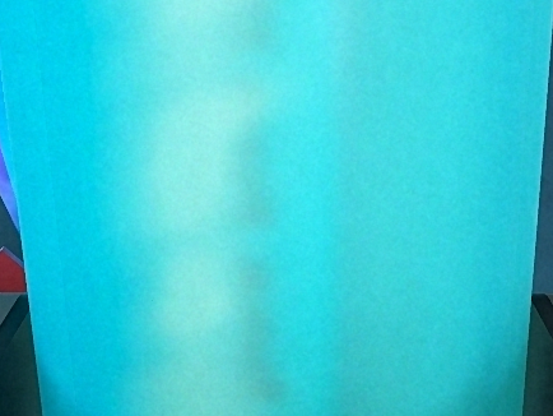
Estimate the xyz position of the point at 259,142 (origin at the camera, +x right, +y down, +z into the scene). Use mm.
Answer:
(-1, -4, 54)

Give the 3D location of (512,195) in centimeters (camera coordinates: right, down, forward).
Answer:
(1.6, -0.1, 6.3)

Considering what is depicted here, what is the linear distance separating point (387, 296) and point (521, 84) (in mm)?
17

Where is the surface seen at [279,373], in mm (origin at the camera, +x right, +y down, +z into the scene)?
(0, 11, 60)

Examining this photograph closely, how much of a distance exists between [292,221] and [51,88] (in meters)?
0.017

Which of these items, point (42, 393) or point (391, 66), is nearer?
point (391, 66)

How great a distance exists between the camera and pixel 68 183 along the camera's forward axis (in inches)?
2.38

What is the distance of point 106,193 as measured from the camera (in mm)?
59

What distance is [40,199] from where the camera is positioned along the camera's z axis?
0.209 feet

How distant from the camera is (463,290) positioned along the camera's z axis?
6.2 cm

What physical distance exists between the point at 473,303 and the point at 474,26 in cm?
1.9

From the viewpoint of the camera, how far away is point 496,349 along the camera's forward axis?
0.219 ft

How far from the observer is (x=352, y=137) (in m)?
0.055

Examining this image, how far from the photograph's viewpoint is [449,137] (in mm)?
57

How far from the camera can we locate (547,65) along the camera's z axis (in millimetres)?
65

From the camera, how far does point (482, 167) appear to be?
0.196ft

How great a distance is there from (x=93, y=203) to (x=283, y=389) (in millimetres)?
17
